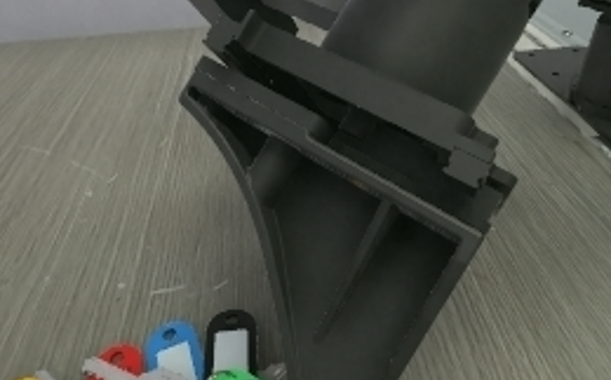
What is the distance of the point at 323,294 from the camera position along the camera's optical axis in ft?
0.443

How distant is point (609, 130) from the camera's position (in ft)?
1.017

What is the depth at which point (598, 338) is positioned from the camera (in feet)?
0.656

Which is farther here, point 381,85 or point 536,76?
point 536,76

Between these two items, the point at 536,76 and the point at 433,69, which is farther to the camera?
the point at 536,76

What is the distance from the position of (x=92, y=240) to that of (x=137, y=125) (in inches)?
4.93

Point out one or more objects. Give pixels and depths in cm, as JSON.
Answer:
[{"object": "blue plastic key tag", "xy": [186, 357], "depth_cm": 19.3}]

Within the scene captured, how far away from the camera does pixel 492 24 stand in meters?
0.134

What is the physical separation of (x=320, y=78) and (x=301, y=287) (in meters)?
0.062

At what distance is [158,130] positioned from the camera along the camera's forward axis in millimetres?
342

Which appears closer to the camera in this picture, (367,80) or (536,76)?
(367,80)

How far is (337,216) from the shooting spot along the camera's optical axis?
0.137 metres

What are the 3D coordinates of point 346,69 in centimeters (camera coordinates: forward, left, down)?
(12.3, -1.1, -3.4)

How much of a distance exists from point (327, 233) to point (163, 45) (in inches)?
16.22

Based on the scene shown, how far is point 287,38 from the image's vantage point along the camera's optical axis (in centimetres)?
13.1

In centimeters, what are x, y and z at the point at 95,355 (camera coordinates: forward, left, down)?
(19.9, 9.4, 7.2)

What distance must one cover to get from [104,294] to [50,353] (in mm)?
34

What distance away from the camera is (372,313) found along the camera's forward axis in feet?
0.426
